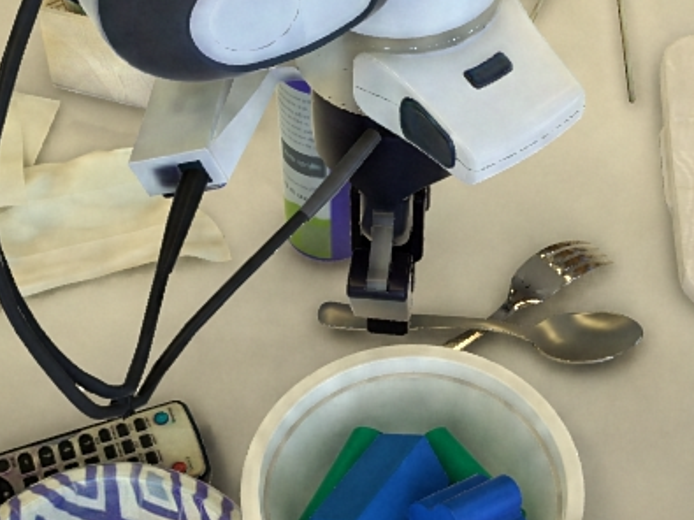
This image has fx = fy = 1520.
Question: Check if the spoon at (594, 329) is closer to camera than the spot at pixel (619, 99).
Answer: Yep.

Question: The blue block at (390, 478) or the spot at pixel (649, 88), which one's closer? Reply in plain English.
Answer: Going with the blue block at (390, 478).

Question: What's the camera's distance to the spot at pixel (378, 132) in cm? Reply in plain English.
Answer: 65 centimeters.

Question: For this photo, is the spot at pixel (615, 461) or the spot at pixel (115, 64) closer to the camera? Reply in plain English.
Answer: That's the spot at pixel (615, 461).

